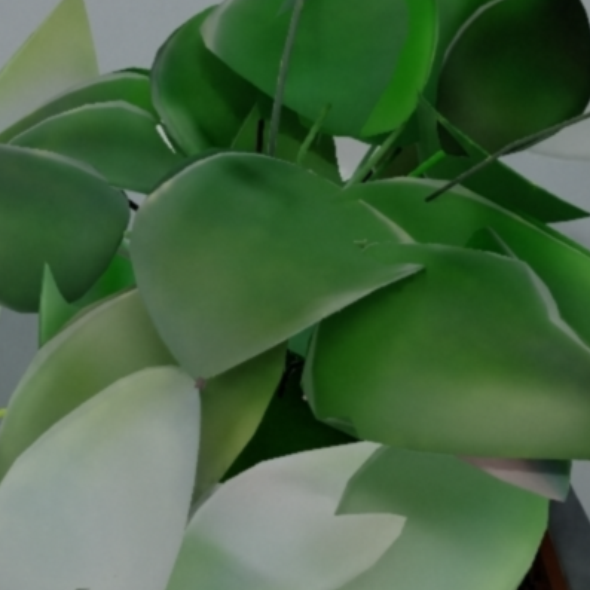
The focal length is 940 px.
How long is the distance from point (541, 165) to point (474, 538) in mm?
148

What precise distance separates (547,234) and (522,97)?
0.018 meters

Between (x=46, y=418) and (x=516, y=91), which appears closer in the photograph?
(x=46, y=418)

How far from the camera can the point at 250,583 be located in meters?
0.106

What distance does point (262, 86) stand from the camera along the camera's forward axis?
0.135m

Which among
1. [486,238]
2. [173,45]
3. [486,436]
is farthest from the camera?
[173,45]

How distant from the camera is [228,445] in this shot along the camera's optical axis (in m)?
0.087

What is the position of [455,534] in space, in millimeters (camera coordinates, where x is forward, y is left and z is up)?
(114, -19, -28)

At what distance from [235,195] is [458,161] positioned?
1.42 inches

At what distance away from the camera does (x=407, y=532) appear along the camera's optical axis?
11.4 cm

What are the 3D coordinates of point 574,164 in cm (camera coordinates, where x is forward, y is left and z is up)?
(24.1, -7.3, 3.4)

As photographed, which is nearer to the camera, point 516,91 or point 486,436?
point 486,436

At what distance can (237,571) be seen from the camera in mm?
108

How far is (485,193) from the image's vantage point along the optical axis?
12.3cm

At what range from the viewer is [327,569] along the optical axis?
4.19 inches

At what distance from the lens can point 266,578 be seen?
10.6cm

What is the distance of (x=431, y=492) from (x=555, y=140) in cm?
9.1
